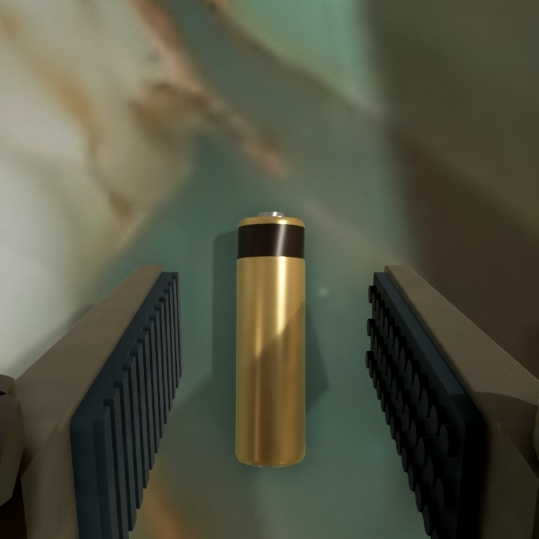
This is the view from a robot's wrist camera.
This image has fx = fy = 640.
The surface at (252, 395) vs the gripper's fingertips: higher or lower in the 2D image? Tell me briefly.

In the 2D image, the surface at (252, 395) appears lower than the gripper's fingertips.

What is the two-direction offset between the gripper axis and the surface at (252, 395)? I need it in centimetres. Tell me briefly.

0.4 cm to the left and 1.7 cm down to line up with the surface at (252, 395).

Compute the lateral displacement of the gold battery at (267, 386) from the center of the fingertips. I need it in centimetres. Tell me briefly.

Approximately 0.1 cm to the left.

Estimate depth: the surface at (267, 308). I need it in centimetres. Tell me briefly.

It's about 12.4 cm away.

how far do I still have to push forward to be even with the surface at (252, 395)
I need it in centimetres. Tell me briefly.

0.6 cm.

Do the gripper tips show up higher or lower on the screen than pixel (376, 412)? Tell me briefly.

The gripper tips are higher in the frame.

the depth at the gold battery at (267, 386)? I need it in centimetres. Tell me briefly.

Somewhere near 12.3 cm.

